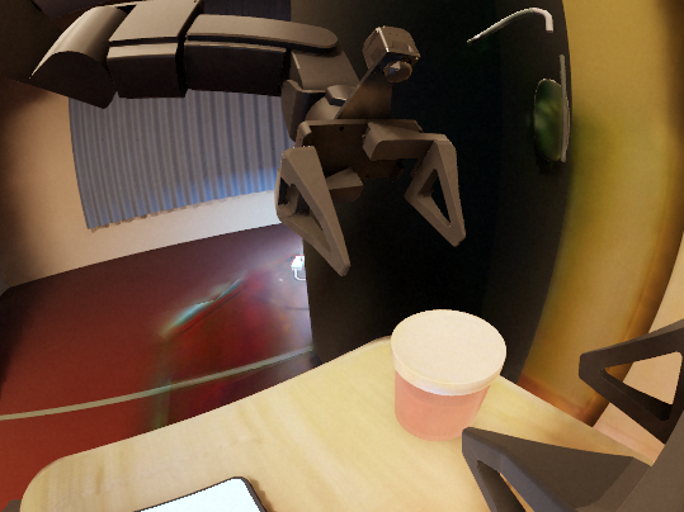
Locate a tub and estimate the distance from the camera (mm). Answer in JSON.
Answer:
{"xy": [410, 404], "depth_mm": 162}

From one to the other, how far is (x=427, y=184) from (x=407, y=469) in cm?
21.4

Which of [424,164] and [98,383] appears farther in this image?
[98,383]

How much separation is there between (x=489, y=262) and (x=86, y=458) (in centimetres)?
45.5

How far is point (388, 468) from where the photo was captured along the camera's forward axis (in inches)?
5.99

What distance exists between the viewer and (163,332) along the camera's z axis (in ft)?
4.532

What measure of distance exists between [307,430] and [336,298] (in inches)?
26.32

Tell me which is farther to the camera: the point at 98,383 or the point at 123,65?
the point at 98,383

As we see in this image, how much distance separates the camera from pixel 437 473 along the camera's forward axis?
0.144m

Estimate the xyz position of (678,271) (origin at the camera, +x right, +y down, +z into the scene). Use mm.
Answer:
(389, 16, 192)

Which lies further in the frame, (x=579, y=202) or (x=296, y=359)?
(x=296, y=359)

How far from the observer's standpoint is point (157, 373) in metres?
1.097

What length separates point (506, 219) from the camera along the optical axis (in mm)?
334

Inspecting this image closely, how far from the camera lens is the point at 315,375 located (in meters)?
0.235

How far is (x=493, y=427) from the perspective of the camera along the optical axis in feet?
0.552

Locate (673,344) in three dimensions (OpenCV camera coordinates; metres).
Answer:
(0.138, 0.036, 0.067)

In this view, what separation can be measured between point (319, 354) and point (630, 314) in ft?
3.518

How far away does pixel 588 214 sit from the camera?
36.8 cm
